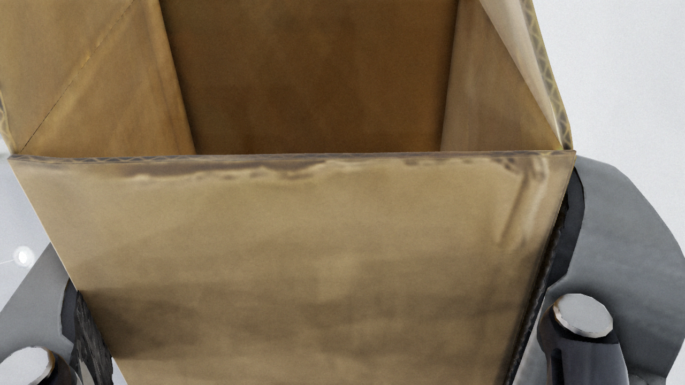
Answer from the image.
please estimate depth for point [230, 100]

roughly 16.0 centimetres

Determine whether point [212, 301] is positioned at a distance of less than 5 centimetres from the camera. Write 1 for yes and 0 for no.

0

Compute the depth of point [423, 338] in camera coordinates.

roughly 10.3 centimetres

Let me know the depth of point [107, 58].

roughly 11.0 centimetres

